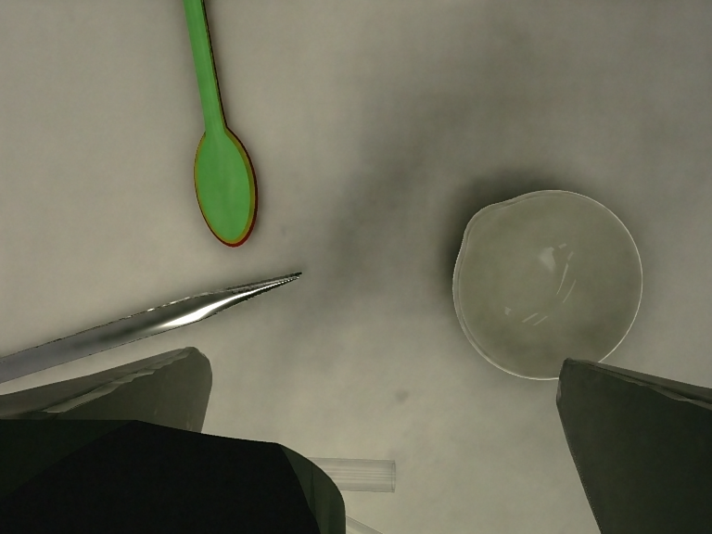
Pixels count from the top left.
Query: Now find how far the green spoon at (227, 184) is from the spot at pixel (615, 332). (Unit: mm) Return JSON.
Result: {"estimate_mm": 147}
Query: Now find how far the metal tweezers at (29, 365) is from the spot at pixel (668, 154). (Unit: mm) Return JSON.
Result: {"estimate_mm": 253}
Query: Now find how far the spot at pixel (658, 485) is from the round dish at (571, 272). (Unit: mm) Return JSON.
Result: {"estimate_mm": 139}
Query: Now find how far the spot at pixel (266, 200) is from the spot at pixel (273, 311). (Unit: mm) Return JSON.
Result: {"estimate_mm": 42}
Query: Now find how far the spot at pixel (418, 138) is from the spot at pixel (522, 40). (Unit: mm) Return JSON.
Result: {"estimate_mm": 52}
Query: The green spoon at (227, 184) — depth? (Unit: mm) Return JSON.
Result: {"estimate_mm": 218}
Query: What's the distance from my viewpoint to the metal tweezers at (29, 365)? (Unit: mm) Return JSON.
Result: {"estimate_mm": 224}
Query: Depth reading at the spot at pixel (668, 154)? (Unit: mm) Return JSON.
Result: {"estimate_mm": 228}
